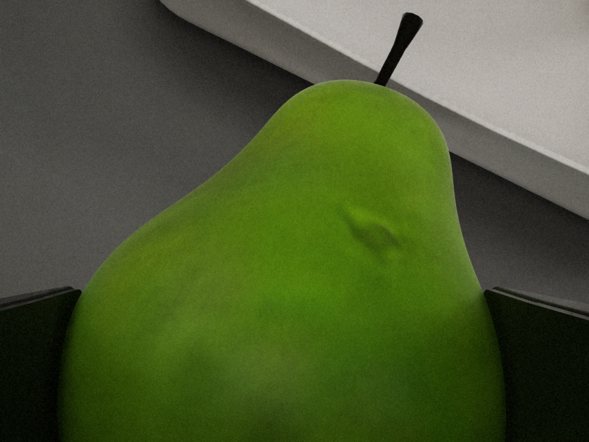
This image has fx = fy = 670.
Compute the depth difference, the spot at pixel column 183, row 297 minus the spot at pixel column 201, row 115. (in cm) About -17.5 cm.
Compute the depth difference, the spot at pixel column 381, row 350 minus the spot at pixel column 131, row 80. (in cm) About -17.8 cm.
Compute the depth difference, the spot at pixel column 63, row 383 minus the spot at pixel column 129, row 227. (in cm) About -16.2 cm.
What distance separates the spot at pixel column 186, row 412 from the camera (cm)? Looks like 7.6 cm.
